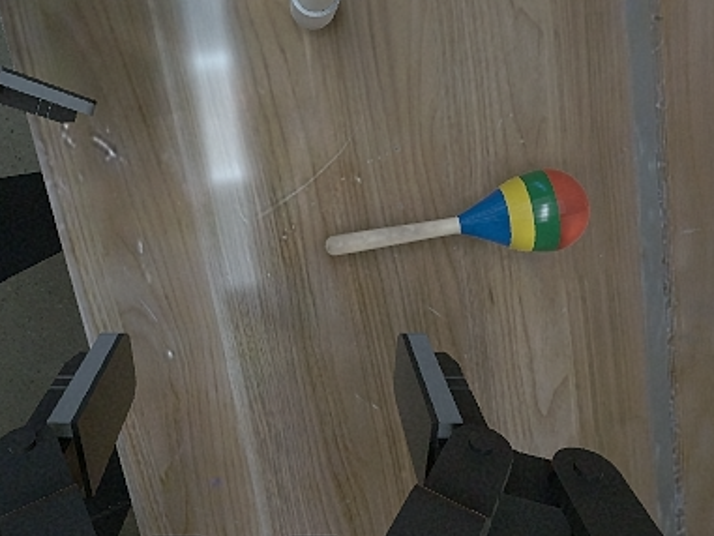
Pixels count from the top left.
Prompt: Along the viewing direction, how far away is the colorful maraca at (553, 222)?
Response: 381 millimetres

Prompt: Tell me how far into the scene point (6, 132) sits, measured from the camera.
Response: 1150 millimetres

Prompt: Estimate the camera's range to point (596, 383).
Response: 486 millimetres

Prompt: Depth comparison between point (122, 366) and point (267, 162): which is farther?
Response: Point (267, 162)

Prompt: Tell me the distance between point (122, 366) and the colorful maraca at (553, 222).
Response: 318 millimetres

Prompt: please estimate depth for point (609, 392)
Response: 489 millimetres

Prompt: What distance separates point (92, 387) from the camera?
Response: 118 millimetres

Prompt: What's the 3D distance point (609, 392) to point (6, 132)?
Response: 1303 millimetres

